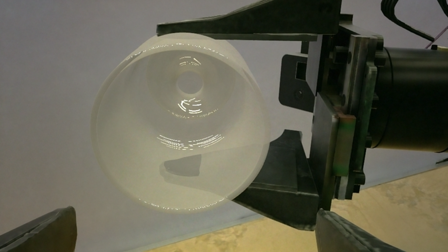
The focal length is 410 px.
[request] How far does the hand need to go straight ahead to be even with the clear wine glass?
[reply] approx. 7.9 centimetres
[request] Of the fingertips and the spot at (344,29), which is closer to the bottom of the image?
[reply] the fingertips
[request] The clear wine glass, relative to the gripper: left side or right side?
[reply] left
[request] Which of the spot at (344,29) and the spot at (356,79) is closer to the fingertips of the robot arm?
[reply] the spot at (356,79)
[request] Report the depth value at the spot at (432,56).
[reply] approx. 21.3 centimetres
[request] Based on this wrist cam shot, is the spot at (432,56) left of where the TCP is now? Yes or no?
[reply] no
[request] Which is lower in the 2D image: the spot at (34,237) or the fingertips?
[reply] the spot at (34,237)
